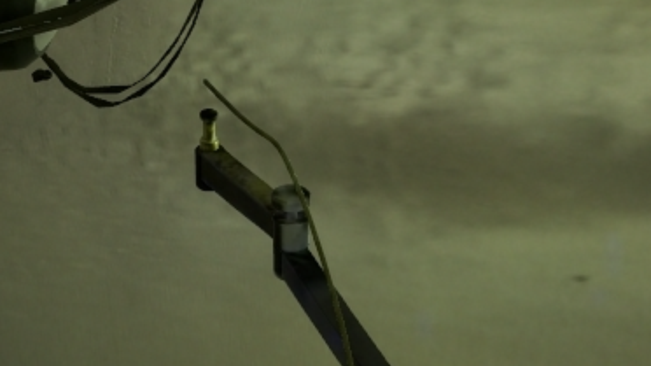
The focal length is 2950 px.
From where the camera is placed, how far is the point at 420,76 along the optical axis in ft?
8.871

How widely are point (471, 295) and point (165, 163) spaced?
0.348 meters

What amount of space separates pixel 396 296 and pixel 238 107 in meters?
0.270

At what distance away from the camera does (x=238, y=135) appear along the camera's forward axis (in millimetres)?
2688

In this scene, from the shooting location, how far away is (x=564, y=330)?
2.883m

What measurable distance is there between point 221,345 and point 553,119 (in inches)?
14.97

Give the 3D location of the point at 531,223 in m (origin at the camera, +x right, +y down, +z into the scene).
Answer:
(0.196, 0.038, 2.813)

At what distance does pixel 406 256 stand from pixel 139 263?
0.849ft

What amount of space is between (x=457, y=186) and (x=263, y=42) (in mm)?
254

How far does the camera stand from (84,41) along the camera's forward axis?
2603 millimetres

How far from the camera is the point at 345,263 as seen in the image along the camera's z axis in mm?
2783

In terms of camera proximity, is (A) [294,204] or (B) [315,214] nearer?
(A) [294,204]

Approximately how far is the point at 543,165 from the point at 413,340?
21.6 centimetres

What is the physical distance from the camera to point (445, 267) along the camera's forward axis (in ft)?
9.229

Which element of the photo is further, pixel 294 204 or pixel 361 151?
pixel 361 151

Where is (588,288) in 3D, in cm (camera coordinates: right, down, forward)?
(25.7, 10.2, 286.6)

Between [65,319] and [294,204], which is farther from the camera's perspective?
[65,319]

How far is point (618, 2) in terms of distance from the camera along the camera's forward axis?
2717 millimetres

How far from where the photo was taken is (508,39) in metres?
2.708

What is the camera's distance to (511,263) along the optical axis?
2.830m

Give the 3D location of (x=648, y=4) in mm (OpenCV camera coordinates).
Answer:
(299, -166, 2726)
